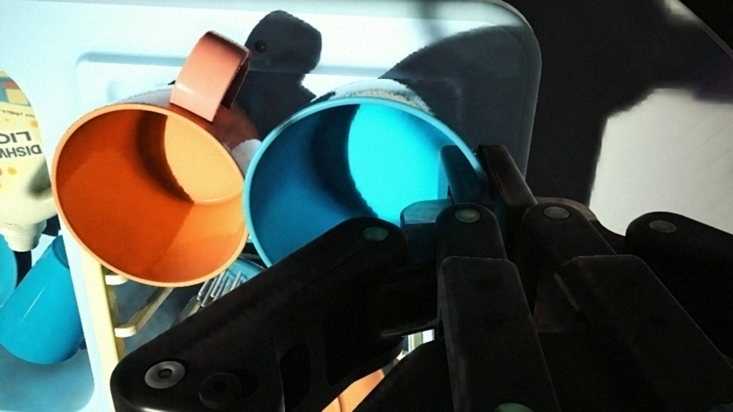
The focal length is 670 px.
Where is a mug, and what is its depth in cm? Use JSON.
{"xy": [172, 189], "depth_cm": 23.1}
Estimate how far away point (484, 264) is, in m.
0.10
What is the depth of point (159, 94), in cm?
18.5
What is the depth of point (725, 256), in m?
0.11
